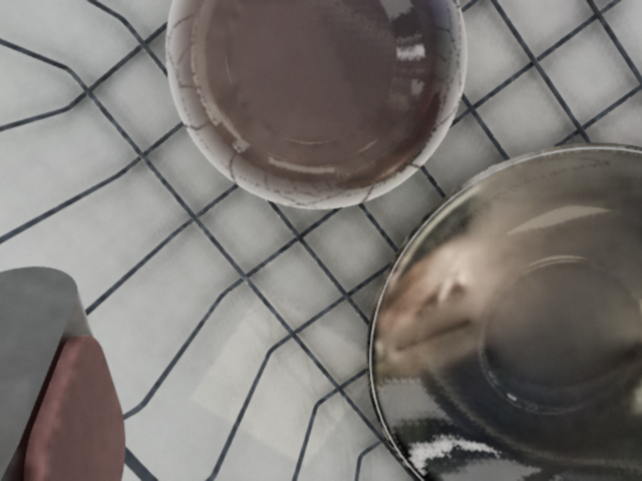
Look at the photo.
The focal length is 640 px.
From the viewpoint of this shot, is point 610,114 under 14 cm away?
No.
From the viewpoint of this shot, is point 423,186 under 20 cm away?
No.
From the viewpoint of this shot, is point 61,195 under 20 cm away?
No.
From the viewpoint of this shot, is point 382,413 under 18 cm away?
No.
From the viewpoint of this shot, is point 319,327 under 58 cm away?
Yes.
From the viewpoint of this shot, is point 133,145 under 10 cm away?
No.
